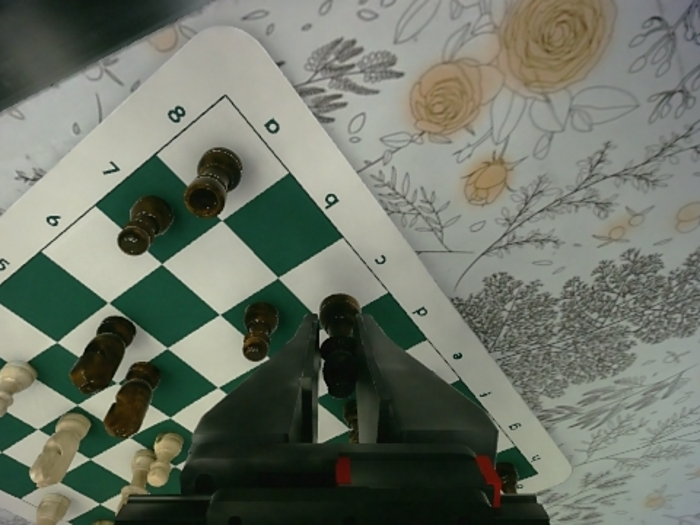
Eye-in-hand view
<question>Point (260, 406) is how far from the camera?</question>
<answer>~103 mm</answer>
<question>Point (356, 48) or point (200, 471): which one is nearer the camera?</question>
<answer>point (200, 471)</answer>
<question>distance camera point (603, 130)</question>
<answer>~177 mm</answer>
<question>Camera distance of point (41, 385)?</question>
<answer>~236 mm</answer>
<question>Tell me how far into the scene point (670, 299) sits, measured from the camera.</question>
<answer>~226 mm</answer>
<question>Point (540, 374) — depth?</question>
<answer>~252 mm</answer>
